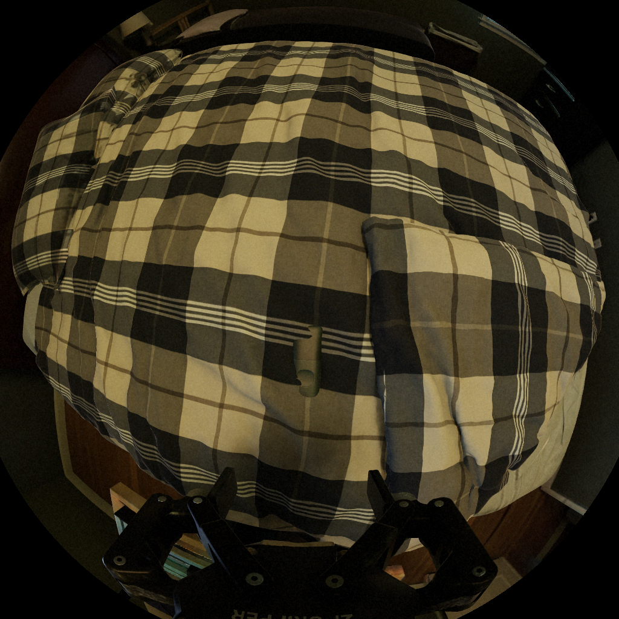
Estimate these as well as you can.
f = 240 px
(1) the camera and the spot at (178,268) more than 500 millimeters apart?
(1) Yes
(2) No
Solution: 2
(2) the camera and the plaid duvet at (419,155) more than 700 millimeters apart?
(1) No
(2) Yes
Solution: 1
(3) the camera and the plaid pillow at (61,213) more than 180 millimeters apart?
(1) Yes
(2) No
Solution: 1
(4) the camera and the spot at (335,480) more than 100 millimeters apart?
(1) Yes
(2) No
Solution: 1
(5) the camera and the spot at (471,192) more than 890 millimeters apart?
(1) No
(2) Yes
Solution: 1
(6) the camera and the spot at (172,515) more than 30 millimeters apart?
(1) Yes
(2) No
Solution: 1
